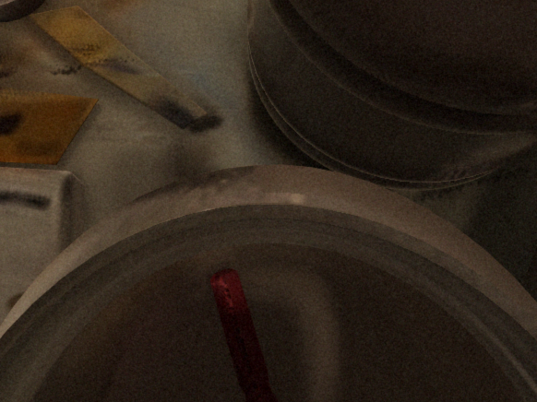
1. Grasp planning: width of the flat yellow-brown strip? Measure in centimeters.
2.0 cm.
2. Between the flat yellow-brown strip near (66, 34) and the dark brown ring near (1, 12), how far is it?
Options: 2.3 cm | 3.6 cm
3.6 cm
